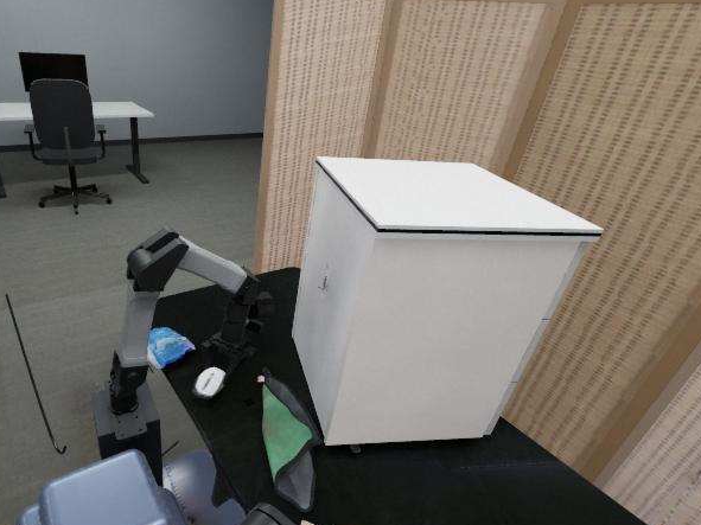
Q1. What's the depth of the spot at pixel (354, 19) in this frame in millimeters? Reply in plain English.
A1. Around 1495 mm.

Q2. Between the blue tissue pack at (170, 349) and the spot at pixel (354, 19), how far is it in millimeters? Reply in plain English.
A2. I'd say 1222 mm.

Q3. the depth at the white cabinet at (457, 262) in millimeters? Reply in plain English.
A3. 791 mm, roughly.

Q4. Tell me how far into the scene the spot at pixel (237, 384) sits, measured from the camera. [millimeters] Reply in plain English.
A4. It's 1076 mm away.

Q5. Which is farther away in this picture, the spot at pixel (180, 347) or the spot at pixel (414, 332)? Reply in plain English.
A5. I think the spot at pixel (180, 347).

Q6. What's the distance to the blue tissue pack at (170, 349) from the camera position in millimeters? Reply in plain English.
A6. The blue tissue pack at (170, 349) sits about 1076 mm away.

